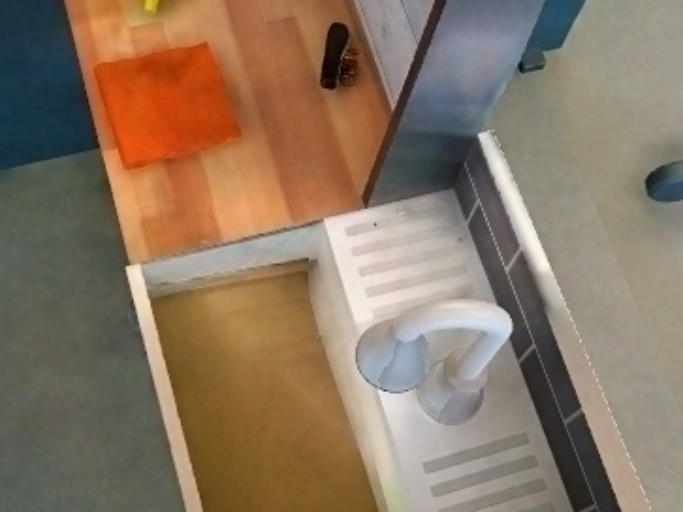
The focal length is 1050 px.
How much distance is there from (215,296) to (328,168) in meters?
0.157

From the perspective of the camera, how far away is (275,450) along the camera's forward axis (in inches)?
35.83

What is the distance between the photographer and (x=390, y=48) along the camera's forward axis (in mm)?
912

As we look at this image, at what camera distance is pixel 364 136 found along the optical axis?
93.9 centimetres

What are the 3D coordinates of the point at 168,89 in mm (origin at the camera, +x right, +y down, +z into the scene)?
(-152, -146, 926)

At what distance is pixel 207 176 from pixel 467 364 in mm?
295

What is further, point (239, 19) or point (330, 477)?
point (239, 19)

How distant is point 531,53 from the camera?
162.4cm

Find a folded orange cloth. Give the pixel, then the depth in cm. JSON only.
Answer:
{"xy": [166, 100], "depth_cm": 92.2}

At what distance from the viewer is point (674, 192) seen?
154.0 centimetres

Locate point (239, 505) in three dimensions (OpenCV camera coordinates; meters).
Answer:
(-0.086, 0.211, 0.890)

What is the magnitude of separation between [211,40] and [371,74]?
5.87 inches

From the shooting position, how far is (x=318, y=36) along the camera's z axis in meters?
0.973

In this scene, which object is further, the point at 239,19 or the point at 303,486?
the point at 239,19

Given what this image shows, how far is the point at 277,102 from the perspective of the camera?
3.096 feet

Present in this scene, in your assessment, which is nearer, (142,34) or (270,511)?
(270,511)

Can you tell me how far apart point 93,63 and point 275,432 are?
0.365 metres

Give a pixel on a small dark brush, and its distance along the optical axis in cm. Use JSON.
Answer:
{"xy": [333, 59], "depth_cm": 93.6}

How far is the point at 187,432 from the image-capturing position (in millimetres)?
909
